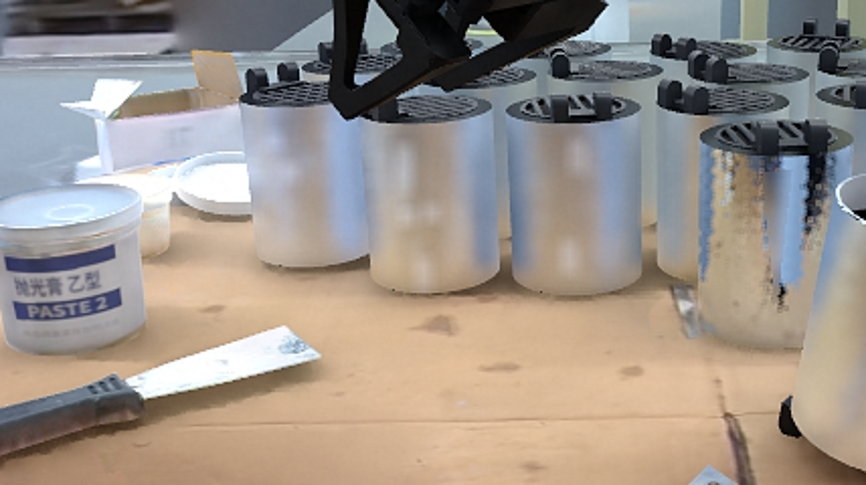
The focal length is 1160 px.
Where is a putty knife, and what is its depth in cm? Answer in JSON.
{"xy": [128, 397], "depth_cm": 56.8}
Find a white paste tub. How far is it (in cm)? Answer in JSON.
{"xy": [98, 302], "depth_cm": 64.4}
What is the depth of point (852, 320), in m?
0.482
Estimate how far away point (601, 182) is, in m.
0.693
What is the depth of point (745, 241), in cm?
61.7
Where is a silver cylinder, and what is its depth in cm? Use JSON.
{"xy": [411, 239], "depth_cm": 71.1}
